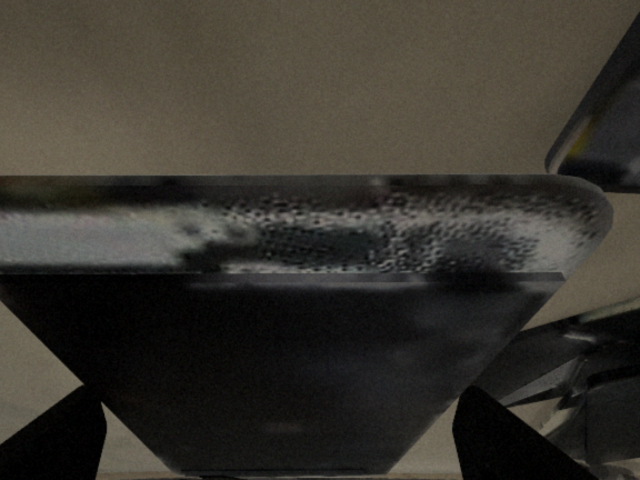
Q1. Along the viewing direction, how far away is the black phone screen located at (301, 339) in centimeters? No need to be exact. Just the number.
A1. 7

Q2. Is the point at (181, 377) or is the point at (321, 430) the farther one from the camera?
A2. point at (321, 430)

Q3. What's the range from the camera to the point at (209, 426) in centimeters? No need to be exact. Just the number.
A3. 11

Q4. How much distance lies between the black phone screen located at (301, 339) and the point at (181, 377), point to point in centimeters? No need to be exact. Just the number.
A4. 3

Q5. I want the one farther from the camera, the point at (411, 305) or the point at (453, 431).
A5. point at (453, 431)

Q6. Can you tell if the point at (26, 186) is closer to the camera than the point at (609, 165)?
A6. Yes

Q7. Distance of the point at (321, 430) relative to the point at (209, 426) in centimeters? No need to be exact. Just the number.
A7. 3

